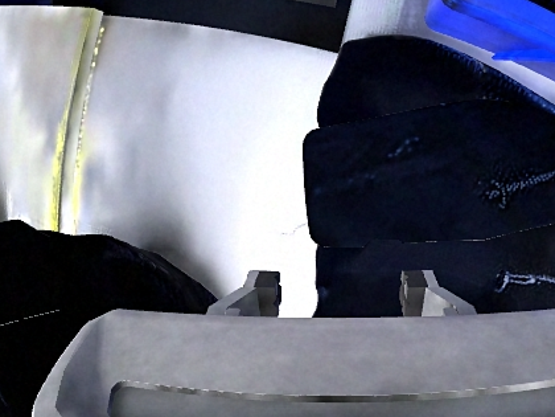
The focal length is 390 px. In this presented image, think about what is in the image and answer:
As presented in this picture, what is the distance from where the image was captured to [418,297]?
16.2cm

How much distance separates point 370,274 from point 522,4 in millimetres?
274

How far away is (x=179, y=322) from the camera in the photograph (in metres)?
0.135

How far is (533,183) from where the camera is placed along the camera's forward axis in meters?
0.308

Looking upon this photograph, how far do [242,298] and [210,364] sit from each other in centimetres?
4.9

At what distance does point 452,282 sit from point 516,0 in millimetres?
277

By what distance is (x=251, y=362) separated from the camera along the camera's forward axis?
11.6 centimetres

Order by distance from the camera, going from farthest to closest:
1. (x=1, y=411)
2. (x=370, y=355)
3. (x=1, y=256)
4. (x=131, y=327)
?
(x=1, y=411) > (x=1, y=256) > (x=131, y=327) > (x=370, y=355)

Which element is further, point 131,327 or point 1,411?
point 1,411

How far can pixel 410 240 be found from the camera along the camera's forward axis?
343mm

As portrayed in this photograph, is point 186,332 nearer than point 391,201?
Yes

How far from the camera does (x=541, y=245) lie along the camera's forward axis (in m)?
0.328

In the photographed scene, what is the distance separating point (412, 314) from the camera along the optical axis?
16.6 centimetres

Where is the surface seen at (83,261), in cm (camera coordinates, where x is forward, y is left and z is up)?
(33.6, 18.4, -4.6)

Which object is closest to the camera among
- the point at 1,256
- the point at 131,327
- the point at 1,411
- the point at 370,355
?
the point at 370,355

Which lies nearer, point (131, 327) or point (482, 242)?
point (131, 327)

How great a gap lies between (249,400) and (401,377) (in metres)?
0.046

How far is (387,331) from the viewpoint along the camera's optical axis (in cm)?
12.2

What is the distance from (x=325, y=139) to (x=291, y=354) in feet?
0.789

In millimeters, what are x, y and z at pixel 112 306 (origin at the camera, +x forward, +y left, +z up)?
(352, 163, -92)

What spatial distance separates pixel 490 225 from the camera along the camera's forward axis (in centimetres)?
32.5

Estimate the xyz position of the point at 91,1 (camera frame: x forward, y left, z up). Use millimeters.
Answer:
(967, 569, 609)

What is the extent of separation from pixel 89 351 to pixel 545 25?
0.812 ft
